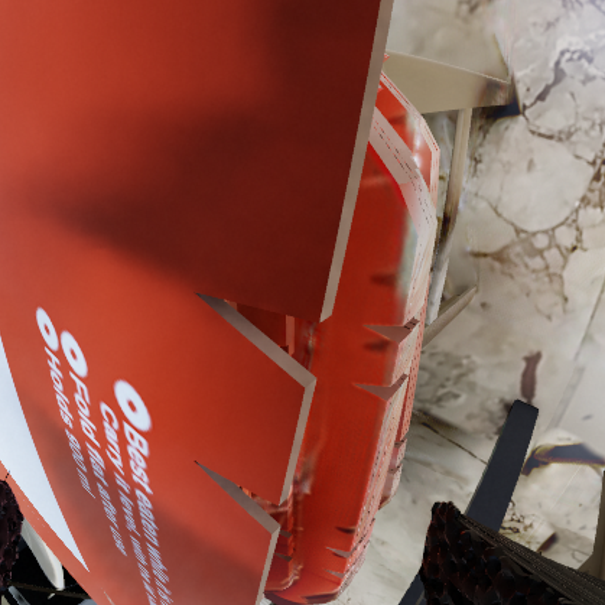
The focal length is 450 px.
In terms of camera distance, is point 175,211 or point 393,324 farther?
point 393,324

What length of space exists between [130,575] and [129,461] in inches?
2.32

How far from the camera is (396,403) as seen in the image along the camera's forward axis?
0.145 meters

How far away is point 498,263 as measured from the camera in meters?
0.574

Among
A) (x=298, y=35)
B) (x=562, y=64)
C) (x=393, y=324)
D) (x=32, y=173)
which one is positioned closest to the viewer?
(x=298, y=35)

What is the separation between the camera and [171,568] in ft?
0.224

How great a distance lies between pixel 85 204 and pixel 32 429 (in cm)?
7.7

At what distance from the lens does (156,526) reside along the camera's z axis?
6.3 cm

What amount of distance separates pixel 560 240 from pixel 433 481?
488mm

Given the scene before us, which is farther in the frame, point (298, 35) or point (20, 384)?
point (20, 384)

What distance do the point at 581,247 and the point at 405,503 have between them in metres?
0.591

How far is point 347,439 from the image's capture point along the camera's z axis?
0.485ft

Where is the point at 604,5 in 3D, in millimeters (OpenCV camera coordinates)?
(357, -354, 370)

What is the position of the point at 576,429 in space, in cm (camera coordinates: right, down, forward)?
(41.5, 18.4, 57.5)

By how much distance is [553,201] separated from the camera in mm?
502

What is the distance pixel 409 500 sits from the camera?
816 millimetres

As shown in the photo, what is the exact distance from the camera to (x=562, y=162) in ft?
1.570

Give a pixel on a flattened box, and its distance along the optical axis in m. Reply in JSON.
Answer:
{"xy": [254, 35], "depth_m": 0.024}
